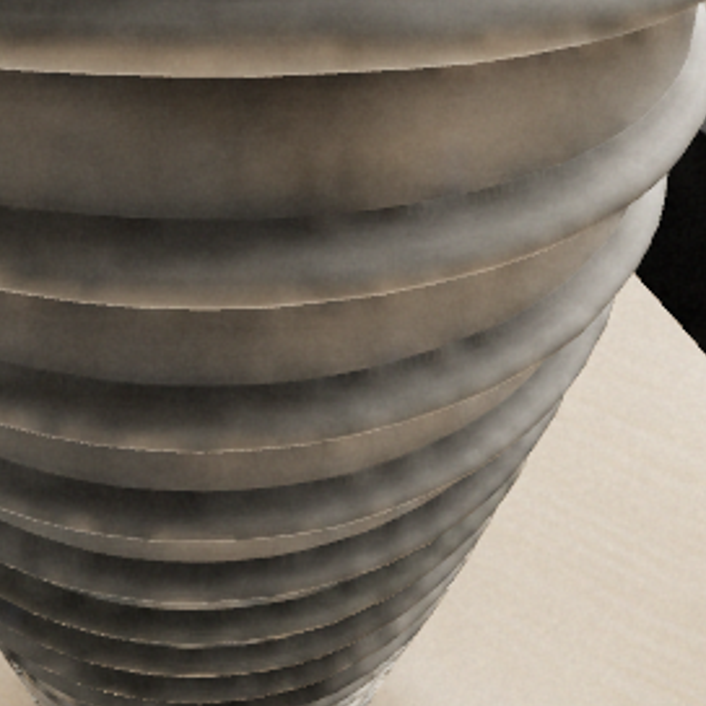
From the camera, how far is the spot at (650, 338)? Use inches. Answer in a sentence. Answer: The distance from the camera to the spot at (650, 338) is 12.2 in.
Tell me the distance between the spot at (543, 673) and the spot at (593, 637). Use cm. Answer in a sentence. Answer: The Euclidean distance from the spot at (543, 673) to the spot at (593, 637) measures 2.0 cm.
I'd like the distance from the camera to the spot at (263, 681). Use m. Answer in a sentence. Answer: In camera coordinates, the spot at (263, 681) has a depth of 0.089 m.
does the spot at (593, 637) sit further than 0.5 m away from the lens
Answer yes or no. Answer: No.
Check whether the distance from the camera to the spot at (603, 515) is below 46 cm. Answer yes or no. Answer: Yes.
